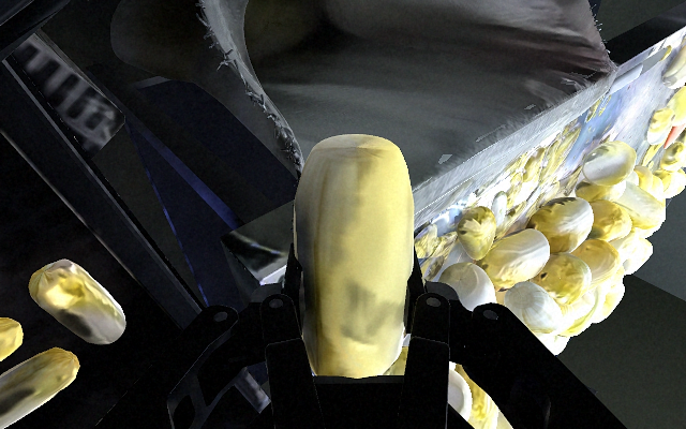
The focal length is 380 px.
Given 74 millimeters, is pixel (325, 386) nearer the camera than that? no
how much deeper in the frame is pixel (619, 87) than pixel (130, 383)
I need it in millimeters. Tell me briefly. Approximately 88 millimeters.
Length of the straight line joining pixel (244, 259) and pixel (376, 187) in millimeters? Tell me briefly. Looks like 172 millimeters.
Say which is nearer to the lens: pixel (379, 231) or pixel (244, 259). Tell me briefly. Pixel (379, 231).
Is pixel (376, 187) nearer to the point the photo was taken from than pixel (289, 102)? yes
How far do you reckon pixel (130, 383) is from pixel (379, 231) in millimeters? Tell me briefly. Estimated: 496 millimeters.
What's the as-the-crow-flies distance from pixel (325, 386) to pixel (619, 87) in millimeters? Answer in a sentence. That's roughly 665 millimeters.
